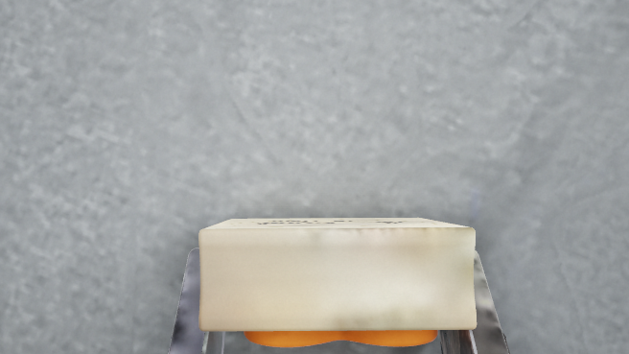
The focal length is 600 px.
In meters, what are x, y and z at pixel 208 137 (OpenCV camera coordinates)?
(-0.028, -0.010, 0.157)

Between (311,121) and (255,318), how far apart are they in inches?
2.57

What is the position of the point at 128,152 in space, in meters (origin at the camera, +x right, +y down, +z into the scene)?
(-0.049, -0.007, 0.156)

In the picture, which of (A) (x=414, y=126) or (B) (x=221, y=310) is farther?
(A) (x=414, y=126)

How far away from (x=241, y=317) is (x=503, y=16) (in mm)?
107

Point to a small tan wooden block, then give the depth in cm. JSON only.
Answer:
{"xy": [368, 264], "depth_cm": 10.9}

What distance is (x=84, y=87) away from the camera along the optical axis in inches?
6.17

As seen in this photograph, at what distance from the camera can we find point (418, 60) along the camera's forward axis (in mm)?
159

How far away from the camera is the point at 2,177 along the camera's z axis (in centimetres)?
15.5

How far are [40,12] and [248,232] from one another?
0.312ft

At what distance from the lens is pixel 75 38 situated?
157 millimetres

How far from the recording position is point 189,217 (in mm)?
157

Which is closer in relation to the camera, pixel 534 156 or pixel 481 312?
pixel 481 312

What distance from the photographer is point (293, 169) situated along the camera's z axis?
15.7cm

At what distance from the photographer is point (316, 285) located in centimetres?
10.9

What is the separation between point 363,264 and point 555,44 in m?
0.09

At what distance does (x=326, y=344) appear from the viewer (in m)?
0.15
